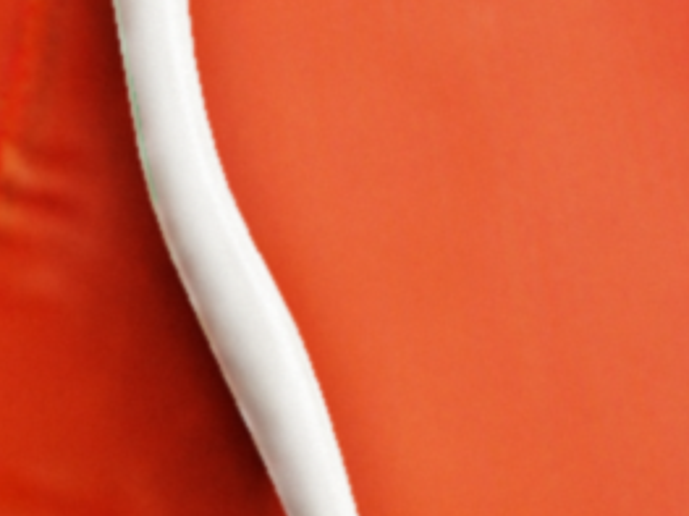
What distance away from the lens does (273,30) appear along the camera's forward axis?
0.16 metres

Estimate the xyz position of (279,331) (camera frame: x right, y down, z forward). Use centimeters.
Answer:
(-0.6, 0.7, 13.5)

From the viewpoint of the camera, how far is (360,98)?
158mm

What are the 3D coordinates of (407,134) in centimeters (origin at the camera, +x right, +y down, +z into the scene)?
(0.7, -1.4, 15.7)

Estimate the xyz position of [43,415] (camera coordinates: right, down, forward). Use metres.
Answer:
(-0.032, 0.017, 0.145)

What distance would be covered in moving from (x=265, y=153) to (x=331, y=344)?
0.02 m

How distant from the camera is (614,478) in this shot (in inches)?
5.74

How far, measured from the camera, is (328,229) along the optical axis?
0.501 ft

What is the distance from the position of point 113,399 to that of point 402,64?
5.0 cm

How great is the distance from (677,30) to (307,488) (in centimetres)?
7.1

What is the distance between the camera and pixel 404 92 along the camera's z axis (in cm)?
15.8

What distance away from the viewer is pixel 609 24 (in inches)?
6.38

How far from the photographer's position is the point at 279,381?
134mm

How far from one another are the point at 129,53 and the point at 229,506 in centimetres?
4.8

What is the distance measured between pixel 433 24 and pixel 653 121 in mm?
28

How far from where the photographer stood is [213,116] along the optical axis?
0.16 meters

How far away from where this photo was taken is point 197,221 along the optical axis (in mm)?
139

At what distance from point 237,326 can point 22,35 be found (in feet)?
0.15
